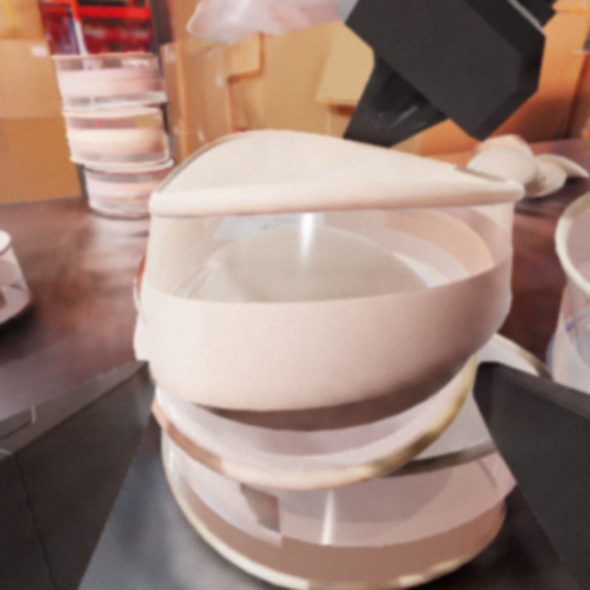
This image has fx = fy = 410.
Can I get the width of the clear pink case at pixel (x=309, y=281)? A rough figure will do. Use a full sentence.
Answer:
The width of the clear pink case at pixel (x=309, y=281) is 9 centimetres.
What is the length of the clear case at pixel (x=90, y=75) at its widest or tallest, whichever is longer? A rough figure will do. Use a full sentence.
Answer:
Physically, the clear case at pixel (x=90, y=75) is about 13 centimetres in length.
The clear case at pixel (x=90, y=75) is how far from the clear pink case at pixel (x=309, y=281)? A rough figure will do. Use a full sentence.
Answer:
Taking depth into account, the clear pink case at pixel (x=309, y=281) and the clear case at pixel (x=90, y=75) are 55 centimetres apart.
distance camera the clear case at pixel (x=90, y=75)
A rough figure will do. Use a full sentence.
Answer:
Judging by eye, the clear case at pixel (x=90, y=75) is 49 centimetres from the camera.
